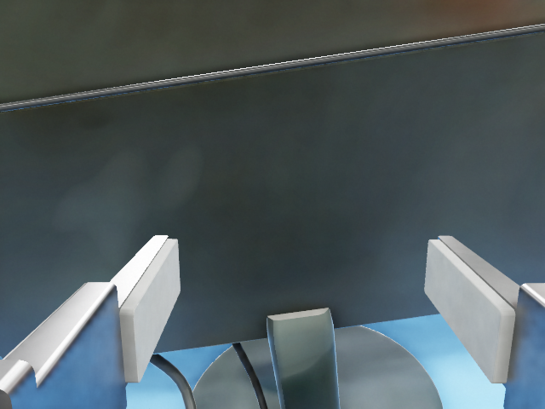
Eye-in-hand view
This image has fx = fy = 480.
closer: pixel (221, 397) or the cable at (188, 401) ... the cable at (188, 401)
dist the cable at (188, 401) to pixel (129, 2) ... 22.3 cm
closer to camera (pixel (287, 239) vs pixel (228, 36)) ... pixel (228, 36)
